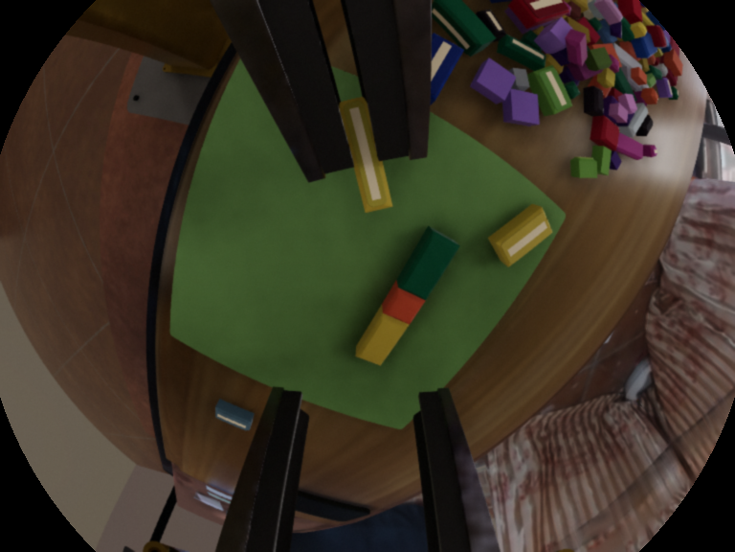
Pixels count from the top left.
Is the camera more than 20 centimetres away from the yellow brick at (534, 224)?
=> No
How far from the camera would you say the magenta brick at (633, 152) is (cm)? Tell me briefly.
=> 9.5 centimetres.
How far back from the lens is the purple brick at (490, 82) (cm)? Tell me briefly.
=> Close to 9.0 centimetres.
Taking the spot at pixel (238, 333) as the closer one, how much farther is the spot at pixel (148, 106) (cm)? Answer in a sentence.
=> That's about 28.0 centimetres.
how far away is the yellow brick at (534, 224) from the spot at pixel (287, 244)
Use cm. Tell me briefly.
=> Straight line: 12.4 centimetres.
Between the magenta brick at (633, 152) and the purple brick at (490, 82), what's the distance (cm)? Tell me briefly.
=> Around 11.3 centimetres, point to point.
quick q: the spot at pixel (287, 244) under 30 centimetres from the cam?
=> Yes
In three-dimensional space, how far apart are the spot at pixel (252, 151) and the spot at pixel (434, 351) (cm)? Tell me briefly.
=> About 15.0 centimetres, straight-line.
